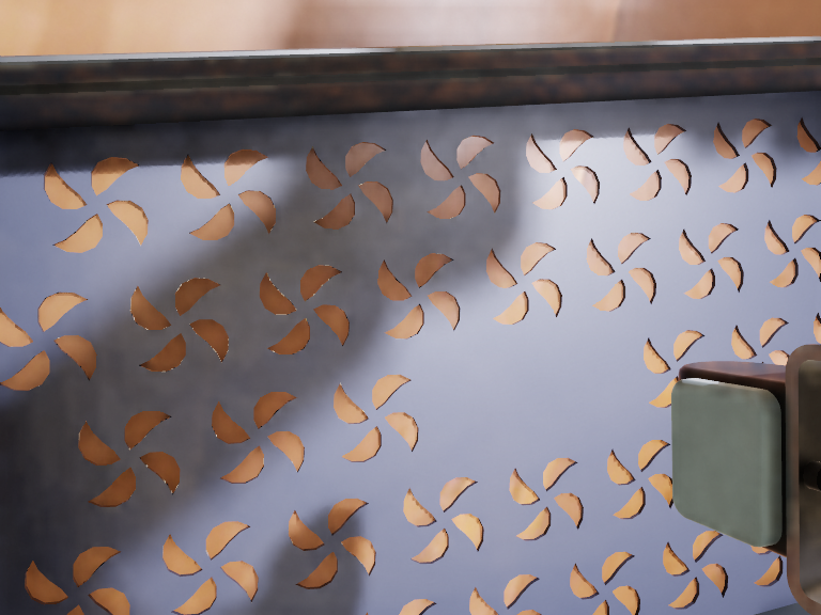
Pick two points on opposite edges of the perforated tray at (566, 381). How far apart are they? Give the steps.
Real size ≈ 16.5 cm
Edge pixels: (410, 46), (410, 601)
Apparent size = 601 − 46 = 555 px
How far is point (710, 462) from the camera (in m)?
0.10
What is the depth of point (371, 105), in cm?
21.1
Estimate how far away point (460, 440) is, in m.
0.23
